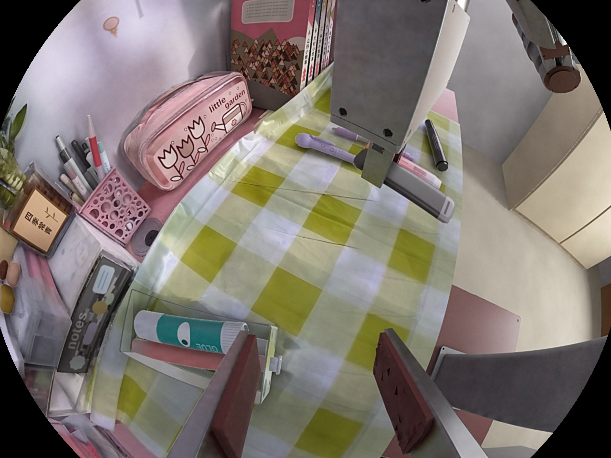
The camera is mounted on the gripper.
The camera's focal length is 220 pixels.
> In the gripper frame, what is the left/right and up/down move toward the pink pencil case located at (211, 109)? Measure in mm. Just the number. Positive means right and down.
(-135, -190)
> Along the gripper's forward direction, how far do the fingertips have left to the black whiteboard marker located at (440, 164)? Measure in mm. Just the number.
224
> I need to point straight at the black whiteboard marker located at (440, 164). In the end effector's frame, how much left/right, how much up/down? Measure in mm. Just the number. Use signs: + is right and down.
(200, -119)
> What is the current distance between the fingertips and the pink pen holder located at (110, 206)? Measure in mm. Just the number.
281
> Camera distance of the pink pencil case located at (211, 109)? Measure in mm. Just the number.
257
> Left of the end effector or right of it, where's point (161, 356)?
left
